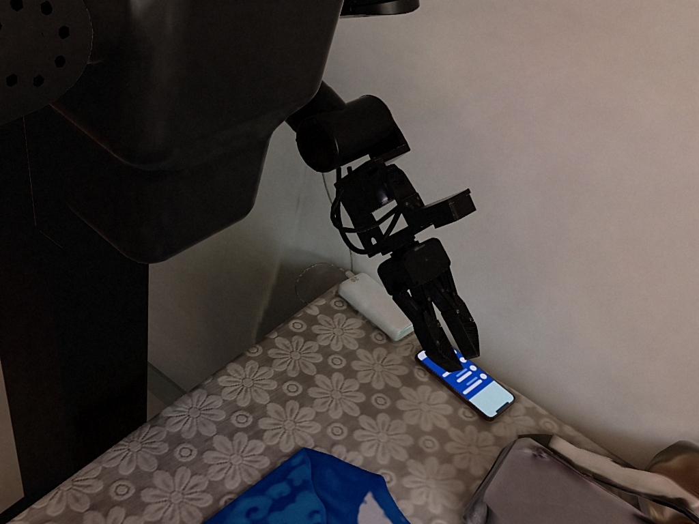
1. For this image, determine the depth of the point at (x=153, y=9). Reply in plain English.
Looks like 0.495 m.
2. The point at (x=131, y=257) nearer to the lens than the point at (x=332, y=95)?
Yes
3. how far between the point at (x=39, y=35) and the point at (x=153, y=9)
Reply in plain English.
My estimate is 0.103 m.
